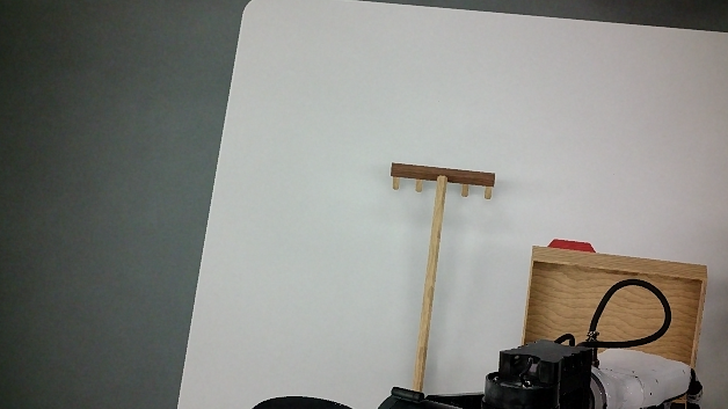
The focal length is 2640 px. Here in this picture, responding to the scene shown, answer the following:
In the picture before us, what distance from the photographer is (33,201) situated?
3.504 m

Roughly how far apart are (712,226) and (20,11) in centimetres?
152.1

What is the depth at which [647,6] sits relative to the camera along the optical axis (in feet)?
12.243

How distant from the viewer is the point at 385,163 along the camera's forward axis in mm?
2479

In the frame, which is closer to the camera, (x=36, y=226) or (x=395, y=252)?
(x=395, y=252)

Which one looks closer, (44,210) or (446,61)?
(446,61)

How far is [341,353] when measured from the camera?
2.350 metres

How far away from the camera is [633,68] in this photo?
2.555 meters

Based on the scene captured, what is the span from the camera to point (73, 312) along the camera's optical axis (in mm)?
3398

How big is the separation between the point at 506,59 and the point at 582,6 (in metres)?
1.191

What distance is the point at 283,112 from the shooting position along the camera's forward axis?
251.3 cm

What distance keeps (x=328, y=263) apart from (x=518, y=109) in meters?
0.257

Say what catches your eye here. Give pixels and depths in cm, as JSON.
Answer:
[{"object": "rake", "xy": [417, 380], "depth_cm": 231.1}]

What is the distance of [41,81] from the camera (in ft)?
11.897

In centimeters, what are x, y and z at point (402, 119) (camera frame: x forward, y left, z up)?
(251.1, -3.7, 8.0)

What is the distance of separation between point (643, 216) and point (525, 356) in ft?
1.515

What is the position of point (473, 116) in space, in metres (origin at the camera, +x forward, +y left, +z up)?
(2.516, -0.104, 0.084)

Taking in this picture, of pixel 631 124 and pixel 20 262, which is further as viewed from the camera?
pixel 20 262
